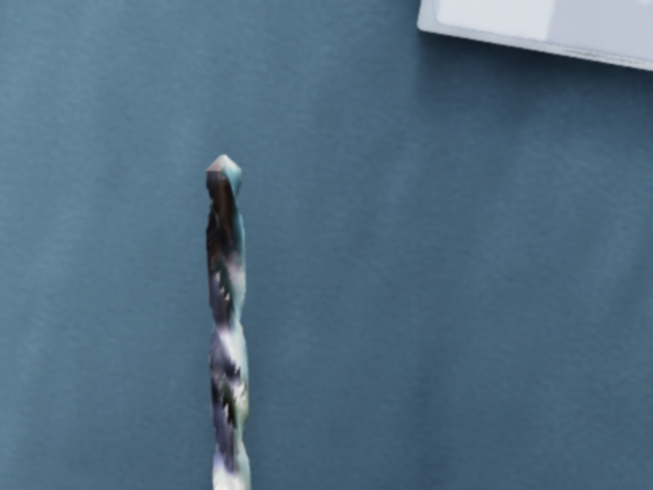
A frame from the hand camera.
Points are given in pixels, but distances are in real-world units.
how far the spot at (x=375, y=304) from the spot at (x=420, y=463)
approximately 0.026 m
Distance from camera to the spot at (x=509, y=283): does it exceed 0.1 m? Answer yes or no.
yes
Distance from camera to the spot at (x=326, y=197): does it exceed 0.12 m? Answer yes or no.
yes
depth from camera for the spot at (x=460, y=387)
approximately 0.215 m
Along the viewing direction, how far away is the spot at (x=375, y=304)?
approximately 0.213 m
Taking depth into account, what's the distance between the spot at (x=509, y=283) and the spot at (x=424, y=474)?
approximately 0.032 m
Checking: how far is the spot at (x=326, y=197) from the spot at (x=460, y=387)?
approximately 0.036 m
